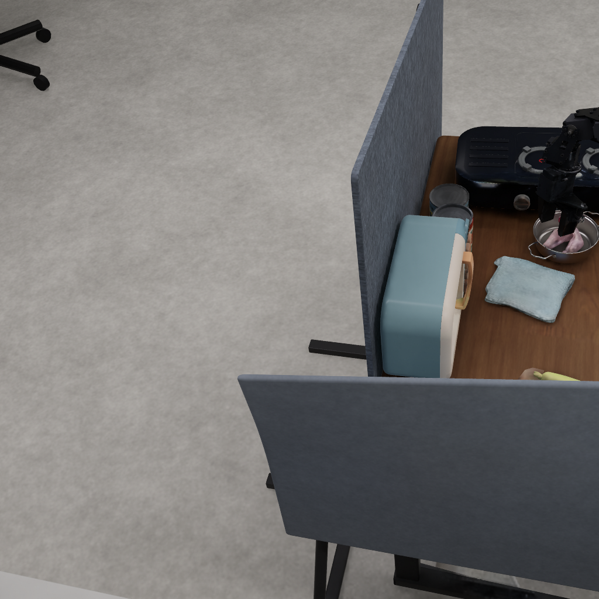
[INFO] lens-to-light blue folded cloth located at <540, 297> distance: 129.0 cm.
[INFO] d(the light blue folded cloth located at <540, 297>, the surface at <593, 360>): 13.2 cm.
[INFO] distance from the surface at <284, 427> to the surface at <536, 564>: 44.3 cm.
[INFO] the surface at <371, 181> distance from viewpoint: 101.6 cm.
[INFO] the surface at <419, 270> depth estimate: 116.4 cm.
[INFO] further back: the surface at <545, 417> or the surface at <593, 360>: The surface at <593, 360>.
